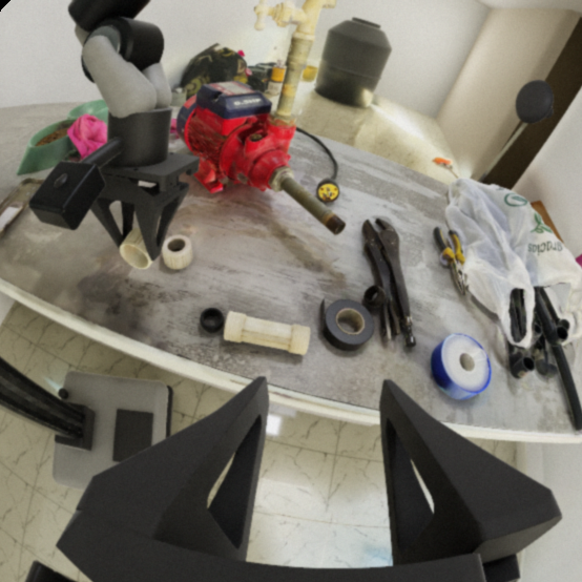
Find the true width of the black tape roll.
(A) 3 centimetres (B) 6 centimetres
B
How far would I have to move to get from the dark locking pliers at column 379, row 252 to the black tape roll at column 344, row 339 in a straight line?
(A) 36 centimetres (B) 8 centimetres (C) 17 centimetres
C
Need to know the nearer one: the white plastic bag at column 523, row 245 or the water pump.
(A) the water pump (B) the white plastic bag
A
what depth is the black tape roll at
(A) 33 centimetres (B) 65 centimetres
A
